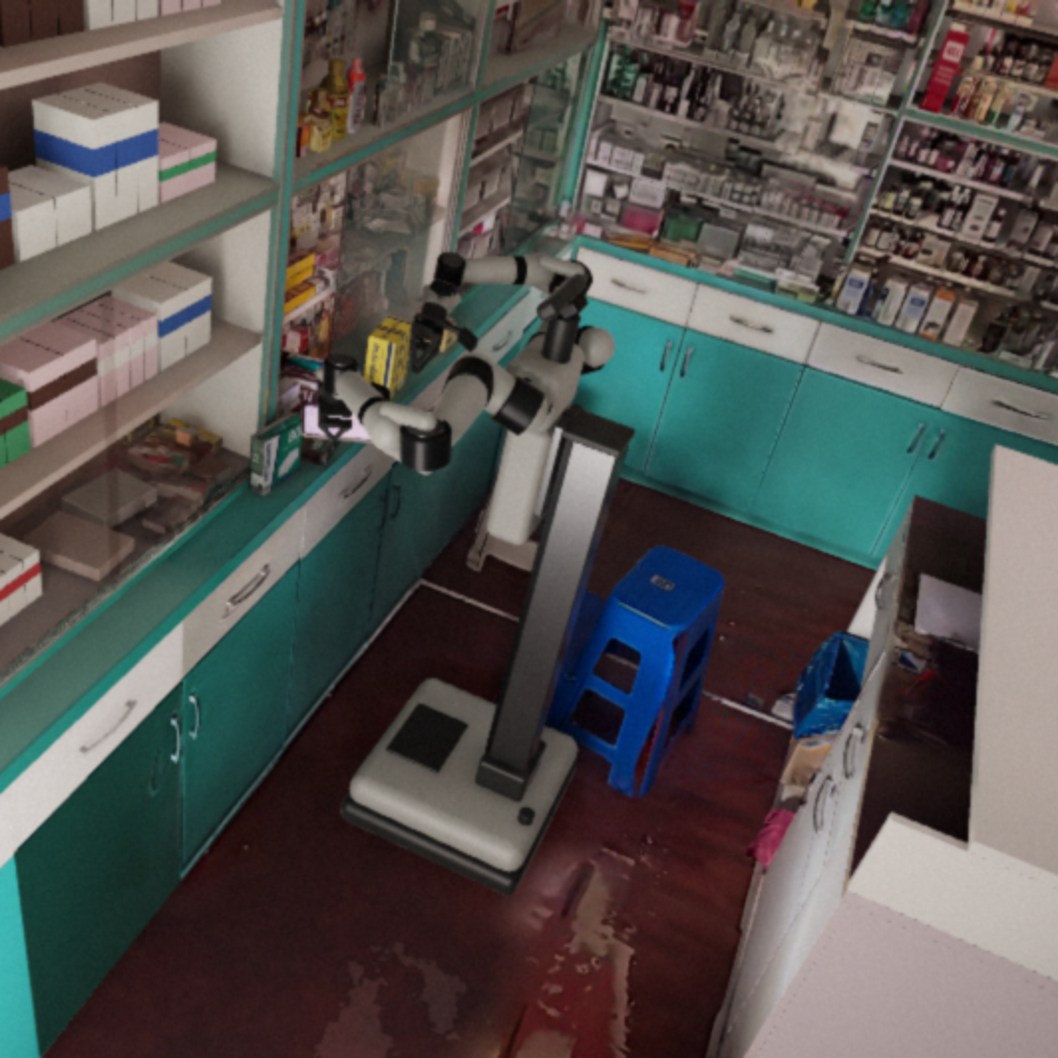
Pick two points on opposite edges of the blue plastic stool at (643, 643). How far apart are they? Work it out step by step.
True size ≈ 62.0 cm
Edge pixels: (608, 761), (673, 549)
Apparent size = √((673 − 608)² + (761 − 549)²) = 222 px
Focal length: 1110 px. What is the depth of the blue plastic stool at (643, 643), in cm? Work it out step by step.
Distance = focal length × true size / apparent size = 1110 × 62.0 / 222 = 310.0 cm
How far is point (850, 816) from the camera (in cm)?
207.0
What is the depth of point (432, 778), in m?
2.806
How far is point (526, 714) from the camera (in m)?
2.664
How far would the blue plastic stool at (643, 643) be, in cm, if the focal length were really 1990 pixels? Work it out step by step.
Distance = focal length × true size / apparent size = 1990 × 62.0 / 222 = 555.8 cm
